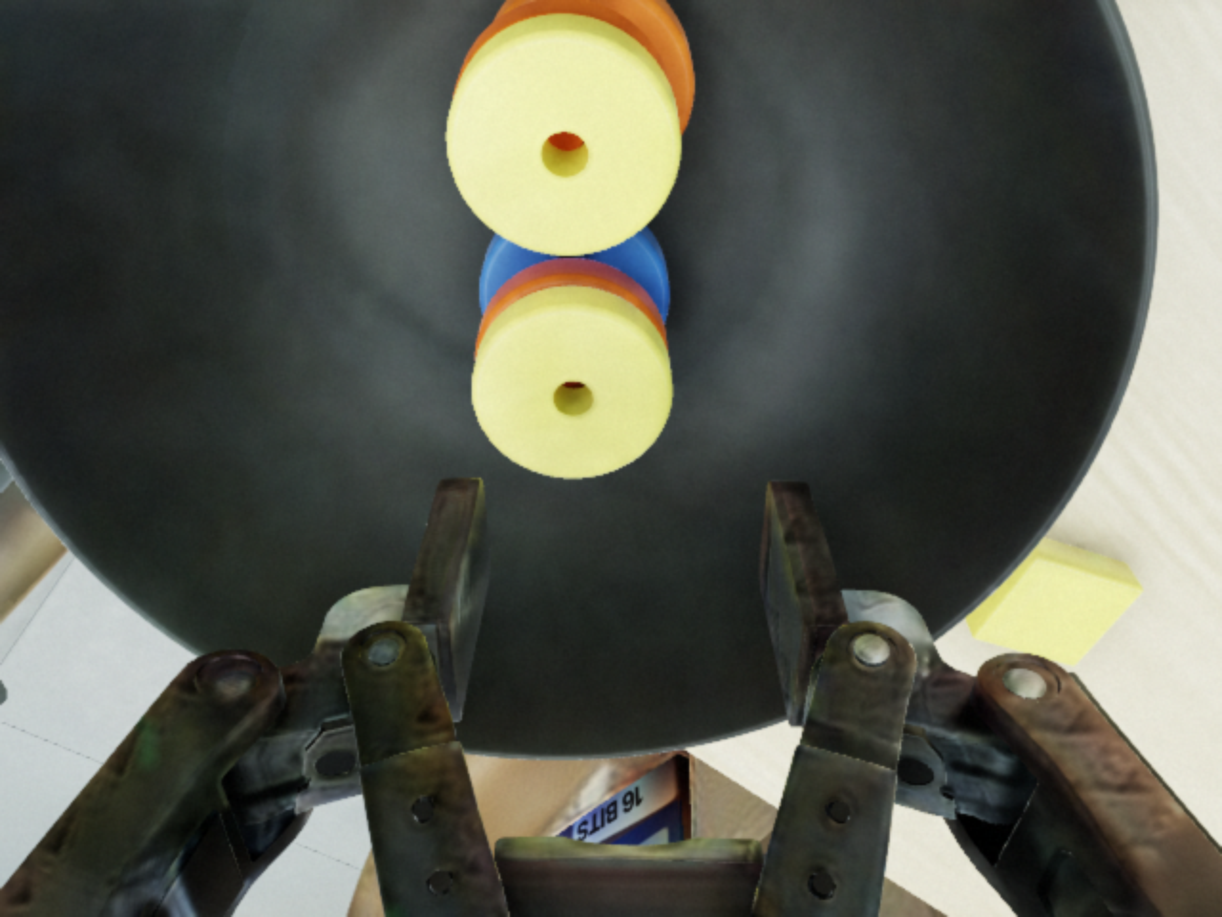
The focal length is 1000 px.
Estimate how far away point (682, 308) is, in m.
0.209
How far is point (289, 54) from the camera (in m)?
0.174
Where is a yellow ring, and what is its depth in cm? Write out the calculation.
Position in the image: (541, 102)
Edges: (564, 13), (564, 255)
Size in pixels = 255 − 13 = 242 px
Physical size ≈ 3.7 cm
Distance from the camera = focal length × physical size ÷ size in pixels = 1000 × 3.7 ÷ 242 = 15.3 cm
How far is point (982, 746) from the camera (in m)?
0.126
